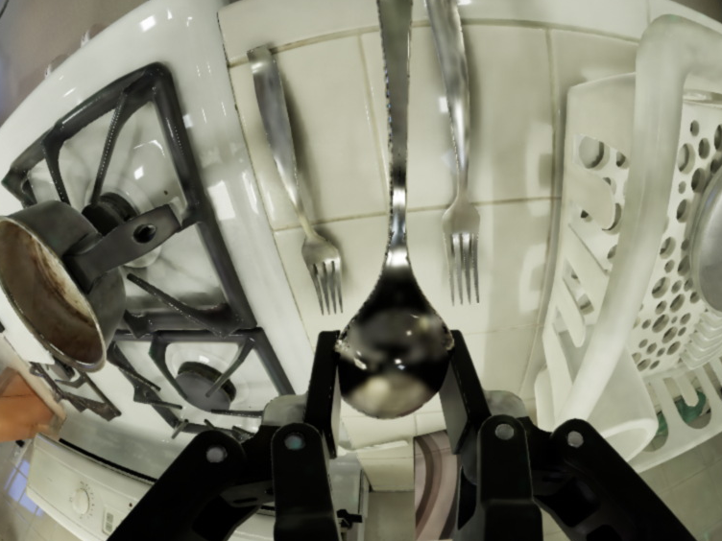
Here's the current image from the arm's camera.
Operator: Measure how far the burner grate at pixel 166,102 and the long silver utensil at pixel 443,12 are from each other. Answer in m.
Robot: 0.175
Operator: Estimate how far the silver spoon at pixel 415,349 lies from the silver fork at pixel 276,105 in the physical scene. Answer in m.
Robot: 0.152
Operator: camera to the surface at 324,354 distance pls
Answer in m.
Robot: 0.094
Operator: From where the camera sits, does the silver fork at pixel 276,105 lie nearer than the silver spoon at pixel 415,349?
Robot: no
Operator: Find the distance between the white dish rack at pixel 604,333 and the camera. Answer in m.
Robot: 0.100
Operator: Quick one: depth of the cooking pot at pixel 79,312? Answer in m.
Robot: 0.250
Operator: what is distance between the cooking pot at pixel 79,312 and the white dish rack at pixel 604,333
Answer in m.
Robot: 0.421
